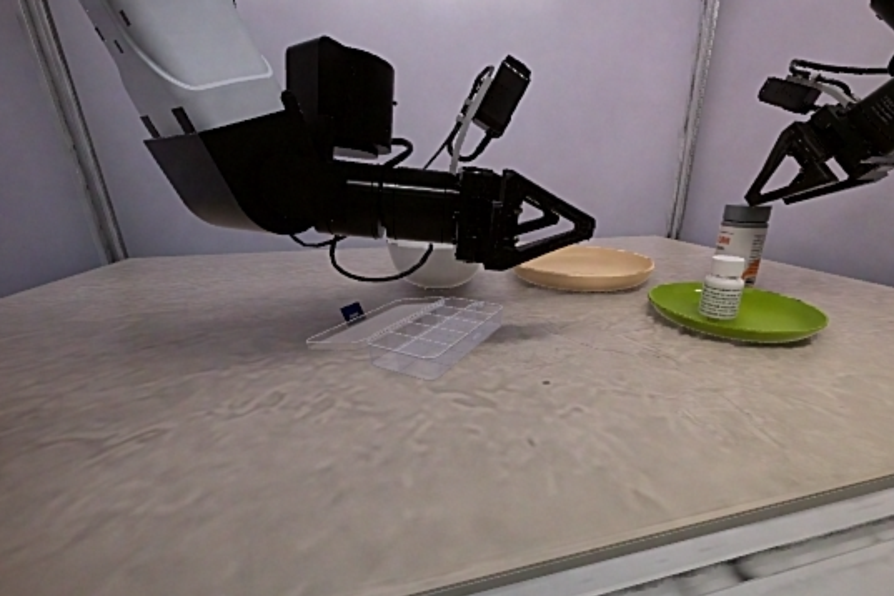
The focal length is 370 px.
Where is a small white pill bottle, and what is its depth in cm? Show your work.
Position in the image: (720, 298)
Edges: (717, 317), (724, 276)
Size in pixels = sqrt((724 - 717)^2 + (317 - 276)^2) = 42 px
Real size ≈ 4.1 cm
Depth = focal length * real size / size in pixels = 370 * 4.1 / 42 = 36.1 cm
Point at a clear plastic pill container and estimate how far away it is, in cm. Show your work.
Position in the image: (397, 335)
Edges: (307, 338), (486, 338)
Size in pixels = 486 - 307 = 179 px
Real size ≈ 15.5 cm
Depth = focal length * real size / size in pixels = 370 * 15.5 / 179 = 32.0 cm
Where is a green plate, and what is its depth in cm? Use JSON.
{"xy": [764, 310], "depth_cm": 39.6}
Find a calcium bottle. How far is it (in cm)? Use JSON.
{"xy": [746, 215], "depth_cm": 44.5}
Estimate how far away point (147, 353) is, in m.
0.309
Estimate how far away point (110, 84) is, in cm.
64.4
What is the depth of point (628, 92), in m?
0.857
